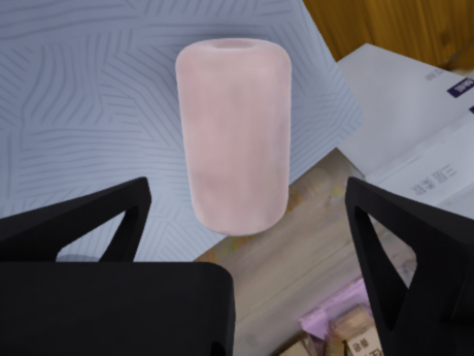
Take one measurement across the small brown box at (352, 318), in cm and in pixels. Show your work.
True span ~ 8.1 cm
Edges: (329, 335), (365, 310)
Span in pixels = sqrt((365 - 329)**2 + (335 - 310)**2) = 44 px
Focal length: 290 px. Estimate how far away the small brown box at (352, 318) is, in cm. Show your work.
Depth = focal length * true span / span in pixels = 290 * 8.1 / 44 = 53.4 cm
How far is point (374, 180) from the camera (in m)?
0.54
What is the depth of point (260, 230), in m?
0.18
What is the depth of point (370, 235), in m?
0.12
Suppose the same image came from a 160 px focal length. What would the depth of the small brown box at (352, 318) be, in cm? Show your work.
Depth = focal length * true span / span in pixels = 160 * 8.1 / 44 = 29.5 cm
